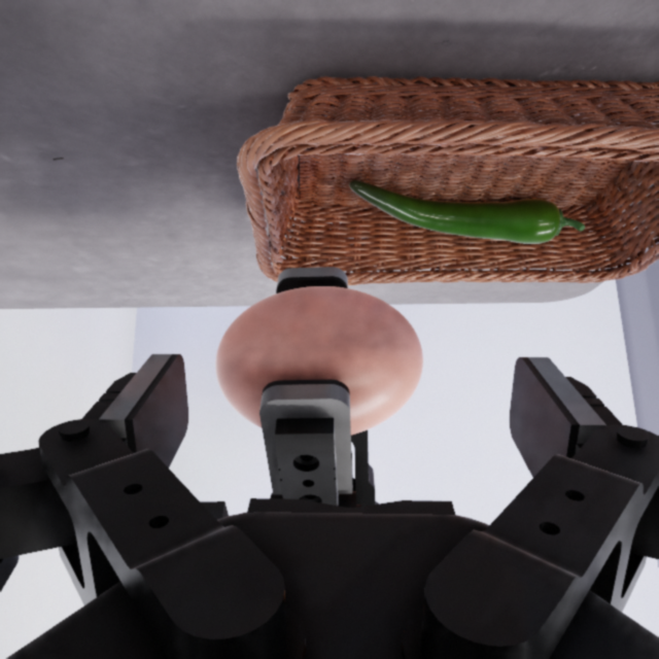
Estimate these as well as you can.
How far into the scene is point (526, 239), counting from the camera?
43.2 centimetres

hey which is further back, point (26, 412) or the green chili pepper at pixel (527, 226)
point (26, 412)

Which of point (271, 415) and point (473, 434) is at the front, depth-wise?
point (271, 415)

